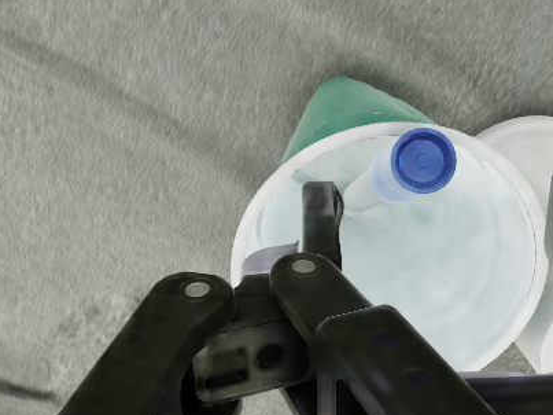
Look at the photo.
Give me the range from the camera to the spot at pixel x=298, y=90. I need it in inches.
12.5 in
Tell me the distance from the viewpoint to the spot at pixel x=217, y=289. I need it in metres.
0.118 m
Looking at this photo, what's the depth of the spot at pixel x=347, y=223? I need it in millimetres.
325 mm
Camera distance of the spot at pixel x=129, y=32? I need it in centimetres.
30.9 cm
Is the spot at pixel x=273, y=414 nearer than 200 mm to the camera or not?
nope
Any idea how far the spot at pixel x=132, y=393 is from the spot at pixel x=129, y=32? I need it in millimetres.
241 mm
